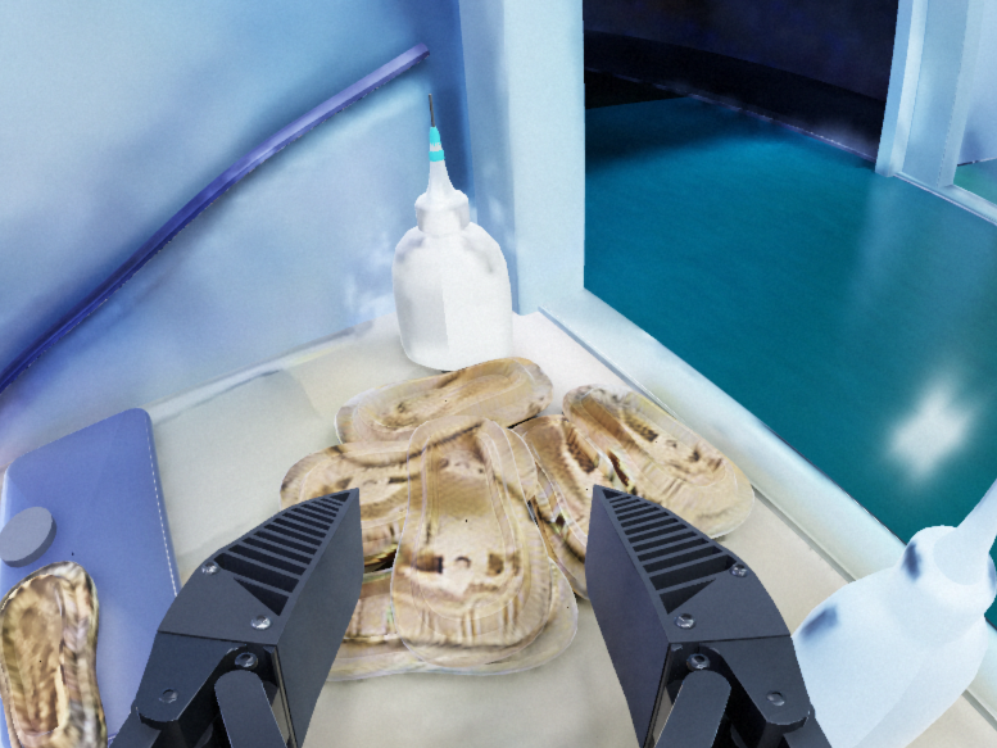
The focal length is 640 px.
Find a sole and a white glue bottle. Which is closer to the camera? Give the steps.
Sole: pixel (477, 529), depth ≈ 18.3 cm
White glue bottle: pixel (461, 267), depth ≈ 24.2 cm
Comparison: 18.3 < 24.2
Closer: sole
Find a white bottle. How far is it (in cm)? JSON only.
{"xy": [916, 626], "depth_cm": 9.6}
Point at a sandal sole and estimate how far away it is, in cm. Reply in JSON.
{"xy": [55, 598], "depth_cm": 17.2}
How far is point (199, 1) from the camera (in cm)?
19.2
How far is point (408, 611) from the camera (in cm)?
16.7
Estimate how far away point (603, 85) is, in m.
0.73
